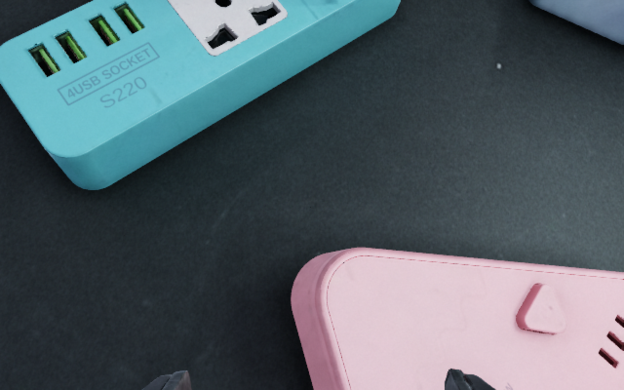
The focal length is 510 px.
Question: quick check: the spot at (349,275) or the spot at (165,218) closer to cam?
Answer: spot at (349,275)

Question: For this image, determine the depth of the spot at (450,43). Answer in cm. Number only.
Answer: 23.3

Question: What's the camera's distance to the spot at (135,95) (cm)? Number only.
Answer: 17.0

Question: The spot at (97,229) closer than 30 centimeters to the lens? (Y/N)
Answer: Y

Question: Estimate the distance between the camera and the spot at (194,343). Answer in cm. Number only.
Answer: 17.7

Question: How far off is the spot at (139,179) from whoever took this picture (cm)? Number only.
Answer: 19.3

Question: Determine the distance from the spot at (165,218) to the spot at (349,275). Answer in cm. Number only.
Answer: 8.2

